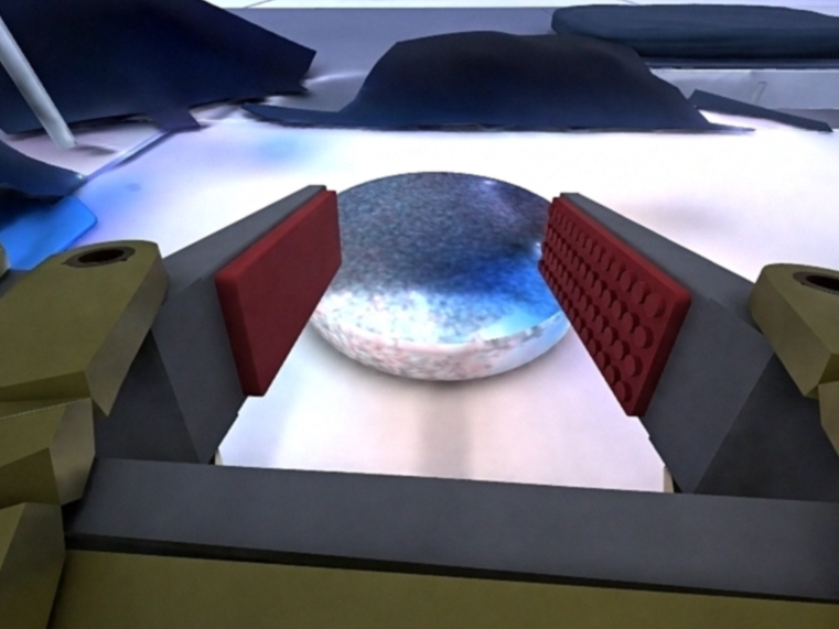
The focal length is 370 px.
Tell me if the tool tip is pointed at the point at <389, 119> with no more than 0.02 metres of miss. No.
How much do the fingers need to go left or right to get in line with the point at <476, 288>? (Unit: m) Right: 0.02 metres.
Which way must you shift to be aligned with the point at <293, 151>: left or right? Left.
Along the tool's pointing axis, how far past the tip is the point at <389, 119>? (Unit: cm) 31 centimetres.
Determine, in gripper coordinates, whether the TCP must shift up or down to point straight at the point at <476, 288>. Down.
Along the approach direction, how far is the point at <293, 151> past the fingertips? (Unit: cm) 24 centimetres.
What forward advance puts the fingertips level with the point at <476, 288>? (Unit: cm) 5 centimetres.
